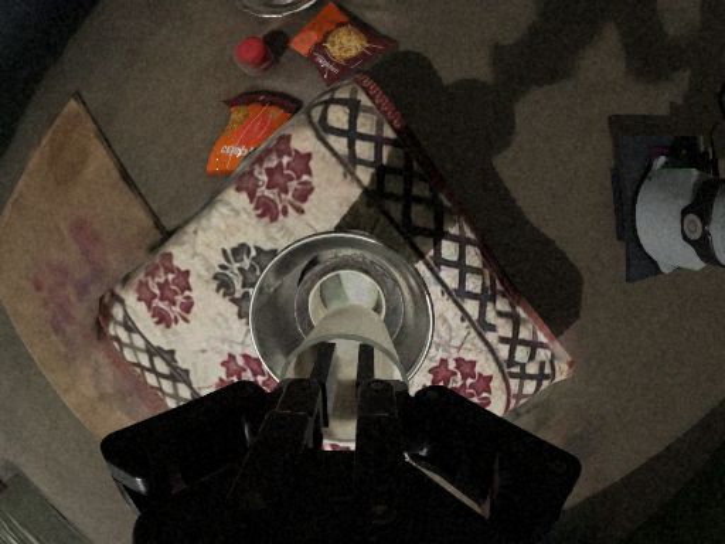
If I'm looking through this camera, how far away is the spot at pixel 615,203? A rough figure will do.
~51 cm.
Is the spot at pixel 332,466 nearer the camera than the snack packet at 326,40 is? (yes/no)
Yes.
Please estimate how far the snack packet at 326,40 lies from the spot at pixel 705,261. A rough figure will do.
~62 cm.
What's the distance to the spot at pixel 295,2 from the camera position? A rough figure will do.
~45 cm.
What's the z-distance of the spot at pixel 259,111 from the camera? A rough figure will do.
~46 cm.
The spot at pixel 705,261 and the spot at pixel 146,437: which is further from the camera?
The spot at pixel 705,261.
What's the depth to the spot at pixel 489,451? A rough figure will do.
~8 cm.
